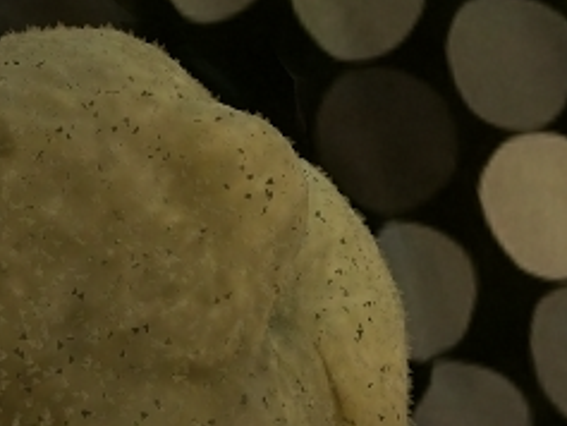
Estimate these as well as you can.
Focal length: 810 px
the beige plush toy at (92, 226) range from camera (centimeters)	11.4
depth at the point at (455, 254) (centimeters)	25.0
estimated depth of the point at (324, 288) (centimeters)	15.0
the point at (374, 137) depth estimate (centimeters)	23.5
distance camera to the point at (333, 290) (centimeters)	15.0
